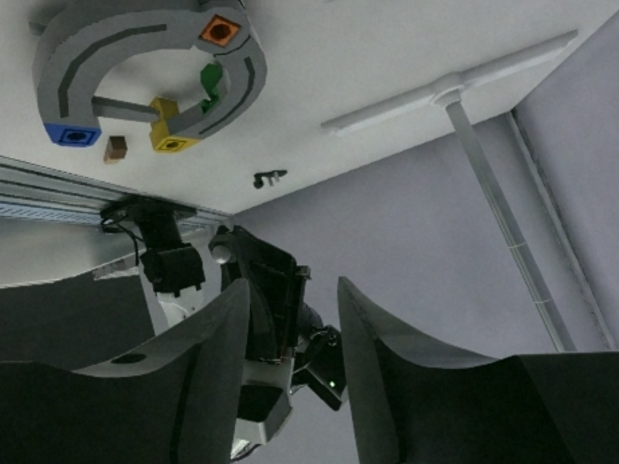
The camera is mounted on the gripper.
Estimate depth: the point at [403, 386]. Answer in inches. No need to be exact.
3 inches
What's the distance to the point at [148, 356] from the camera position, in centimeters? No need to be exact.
7 centimeters
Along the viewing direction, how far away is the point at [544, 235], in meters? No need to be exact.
0.77 meters
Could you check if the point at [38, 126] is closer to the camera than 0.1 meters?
No
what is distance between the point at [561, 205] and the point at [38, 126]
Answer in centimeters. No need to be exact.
92 centimeters
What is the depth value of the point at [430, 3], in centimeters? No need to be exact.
29 centimeters
